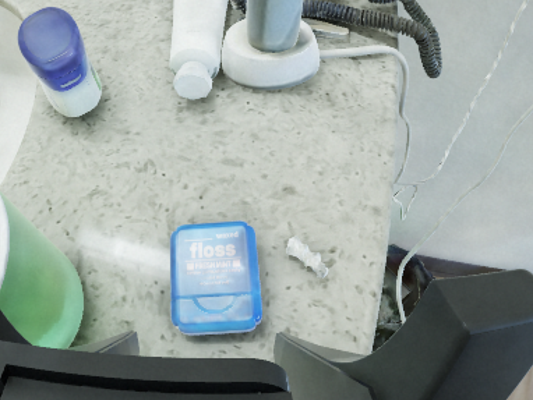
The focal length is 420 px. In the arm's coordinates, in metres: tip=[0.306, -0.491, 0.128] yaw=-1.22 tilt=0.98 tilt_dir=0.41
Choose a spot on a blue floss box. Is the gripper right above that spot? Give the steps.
Blue floss box: pixel (219, 287)
Where the gripper would land: (213, 348)
Offset right in the image: about 0.004 m
Offset up in the image: about 0.026 m
Image right, in the arm's axes = (cos(yaw), sin(yaw)) = (cos(-1.22), sin(-1.22)) = (0.344, -0.939)
Image up, in the arm's axes = (-sin(yaw), cos(yaw)) = (0.939, 0.344)
Move = offset right * image right + offset up * image up = 0.004 * (0.344, -0.939) + 0.026 * (0.939, 0.344) = (0.026, 0.005) m
Target = tip + move = (0.306, -0.491) + (0.026, 0.005) = (0.332, -0.486) m
Length of the move = sqrt(0.026^2 + 0.005^2) = 0.026 m
Lined up (within 0.02 m)? 0.026 >= 0.02, so no
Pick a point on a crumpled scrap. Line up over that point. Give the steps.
Crumpled scrap: pixel (303, 251)
Where the gripper would land: (213, 348)
Offset right in the image: about 0.044 m
Offset up in the image: about 0.045 m
Image right, in the arm's axes = (cos(yaw), sin(yaw)) = (cos(-1.22), sin(-1.22)) = (0.344, -0.939)
Image up, in the arm's axes = (-sin(yaw), cos(yaw)) = (0.939, 0.344)
Move = offset right * image right + offset up * image up = 0.044 * (0.344, -0.939) + 0.045 * (0.939, 0.344) = (0.057, -0.026) m
Target = tip + move = (0.306, -0.491) + (0.057, -0.026) = (0.363, -0.517) m
Length of the move = sqrt(0.057^2 + (-0.026)^2) = 0.063 m
Already lined up (within 0.02 m)? 0.063 >= 0.02, so no
